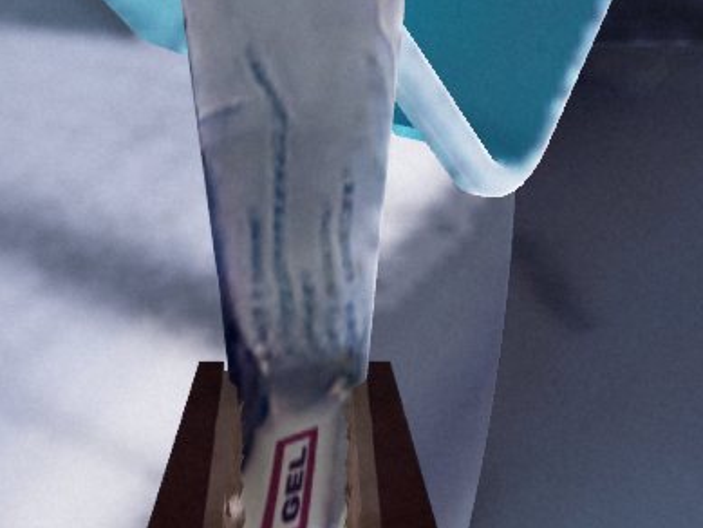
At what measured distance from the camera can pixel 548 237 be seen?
3.904 feet

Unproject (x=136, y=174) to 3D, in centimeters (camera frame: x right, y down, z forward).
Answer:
(-9.0, -3.7, 58.4)

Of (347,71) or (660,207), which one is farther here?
(660,207)

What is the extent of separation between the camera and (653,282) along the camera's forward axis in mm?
1125

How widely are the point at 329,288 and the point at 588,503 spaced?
32.36 inches

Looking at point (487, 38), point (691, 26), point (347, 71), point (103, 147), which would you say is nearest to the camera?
point (347, 71)

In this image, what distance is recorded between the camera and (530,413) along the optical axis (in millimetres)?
1042

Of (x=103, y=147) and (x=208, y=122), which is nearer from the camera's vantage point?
(x=208, y=122)

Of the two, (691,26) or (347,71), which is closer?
(347,71)

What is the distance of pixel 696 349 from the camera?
1061 mm

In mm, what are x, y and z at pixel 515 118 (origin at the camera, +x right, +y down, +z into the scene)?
(59, -53, 506)

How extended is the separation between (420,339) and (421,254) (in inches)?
2.17

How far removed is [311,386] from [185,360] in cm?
46.7

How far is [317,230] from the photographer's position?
0.18 meters

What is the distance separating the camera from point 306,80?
0.566 ft

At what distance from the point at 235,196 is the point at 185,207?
443mm

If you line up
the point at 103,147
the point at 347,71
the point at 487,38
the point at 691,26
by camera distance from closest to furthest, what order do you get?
the point at 347,71, the point at 487,38, the point at 103,147, the point at 691,26

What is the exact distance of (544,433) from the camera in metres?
1.02

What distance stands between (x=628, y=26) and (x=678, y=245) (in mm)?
193

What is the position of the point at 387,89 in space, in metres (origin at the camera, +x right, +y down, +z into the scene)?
(0.005, -0.022, 0.174)

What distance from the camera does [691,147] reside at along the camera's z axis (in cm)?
125.0

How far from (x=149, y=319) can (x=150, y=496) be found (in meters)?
0.09

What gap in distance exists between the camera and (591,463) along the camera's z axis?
99.5 cm
